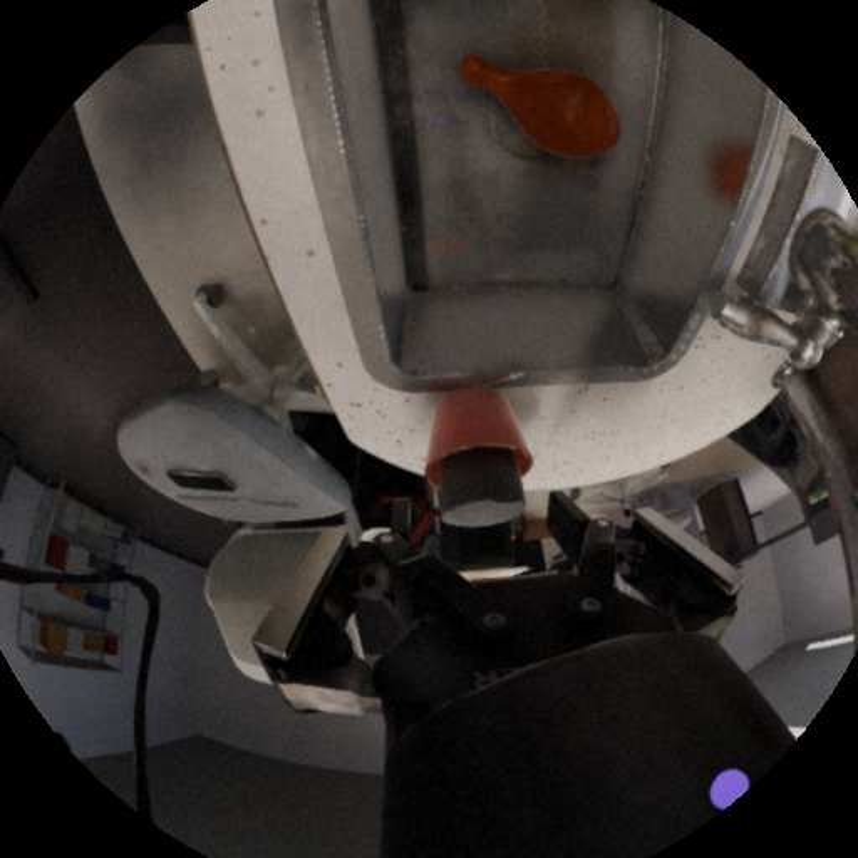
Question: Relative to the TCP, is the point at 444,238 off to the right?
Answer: no

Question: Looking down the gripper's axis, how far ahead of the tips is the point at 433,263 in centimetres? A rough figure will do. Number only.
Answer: 5

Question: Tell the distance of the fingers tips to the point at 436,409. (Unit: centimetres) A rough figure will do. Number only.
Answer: 6

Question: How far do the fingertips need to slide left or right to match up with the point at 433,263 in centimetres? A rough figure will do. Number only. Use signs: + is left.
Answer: 2

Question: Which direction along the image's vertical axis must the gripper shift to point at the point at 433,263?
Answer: up

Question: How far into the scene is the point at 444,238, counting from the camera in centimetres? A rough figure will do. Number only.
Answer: 17

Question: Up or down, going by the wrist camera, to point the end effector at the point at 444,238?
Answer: up

